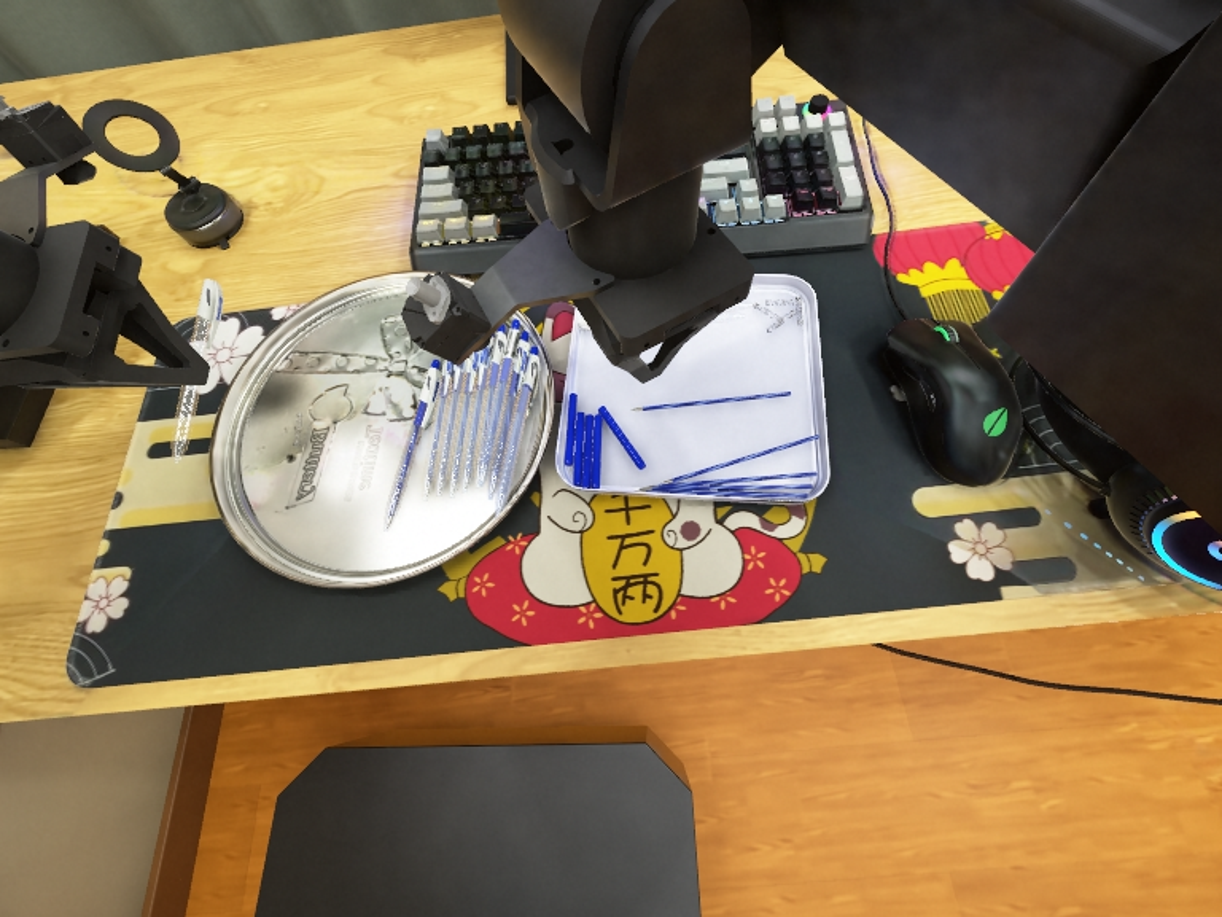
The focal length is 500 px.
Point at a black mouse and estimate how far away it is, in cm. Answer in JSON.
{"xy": [961, 424], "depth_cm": 31.3}
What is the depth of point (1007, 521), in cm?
32.4
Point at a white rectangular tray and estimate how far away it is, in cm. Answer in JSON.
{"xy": [785, 358], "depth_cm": 37.6}
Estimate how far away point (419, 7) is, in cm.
62.4
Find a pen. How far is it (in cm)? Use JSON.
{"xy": [484, 459], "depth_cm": 34.6}
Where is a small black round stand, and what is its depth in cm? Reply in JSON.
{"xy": [218, 212], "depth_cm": 45.6}
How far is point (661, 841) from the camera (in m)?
0.683
